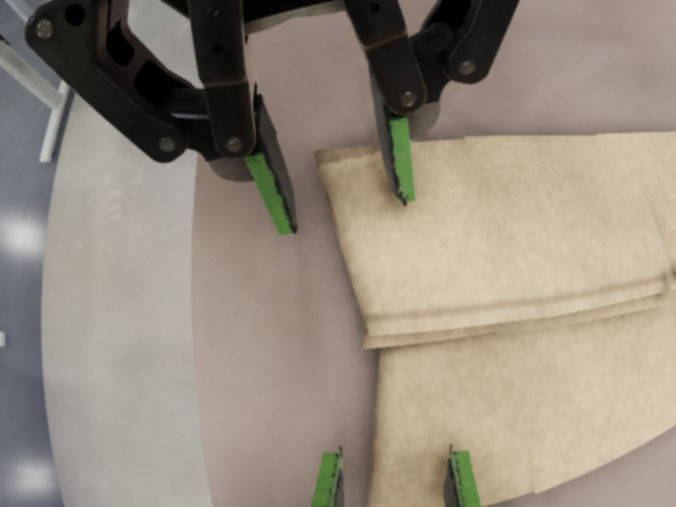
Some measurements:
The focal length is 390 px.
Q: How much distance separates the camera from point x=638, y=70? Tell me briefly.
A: Close to 165 millimetres.
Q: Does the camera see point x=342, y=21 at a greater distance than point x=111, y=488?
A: No.
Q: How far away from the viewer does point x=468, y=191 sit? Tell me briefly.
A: About 142 millimetres from the camera.
